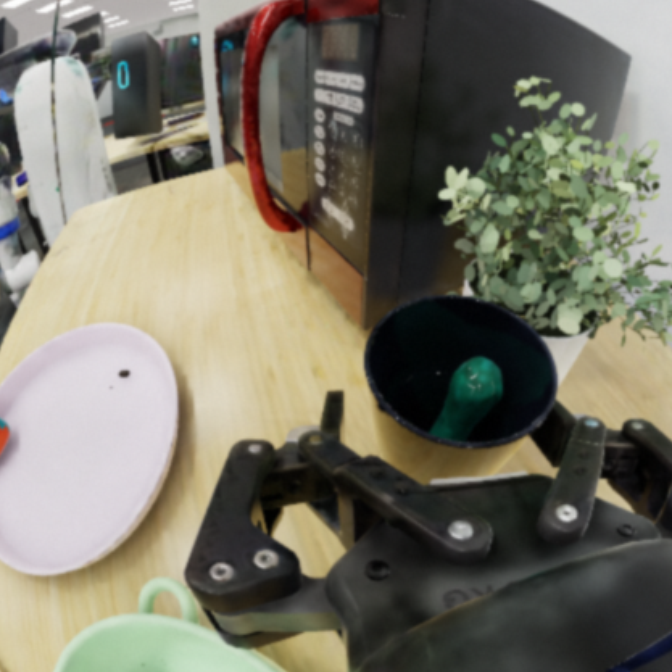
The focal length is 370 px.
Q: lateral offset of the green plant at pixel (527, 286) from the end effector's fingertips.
1.8 inches to the right

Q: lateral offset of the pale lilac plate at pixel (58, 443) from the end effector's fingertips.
11.8 inches to the left

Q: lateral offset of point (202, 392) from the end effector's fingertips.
6.6 inches to the left

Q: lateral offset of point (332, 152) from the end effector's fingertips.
2.1 inches to the left

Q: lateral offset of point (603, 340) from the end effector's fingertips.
8.3 inches to the right

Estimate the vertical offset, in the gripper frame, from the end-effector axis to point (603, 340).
1.0 inches down

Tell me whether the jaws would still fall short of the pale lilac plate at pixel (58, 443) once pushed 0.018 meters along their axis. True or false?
true

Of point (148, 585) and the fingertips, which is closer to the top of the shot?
the fingertips

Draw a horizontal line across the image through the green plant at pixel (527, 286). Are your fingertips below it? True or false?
true

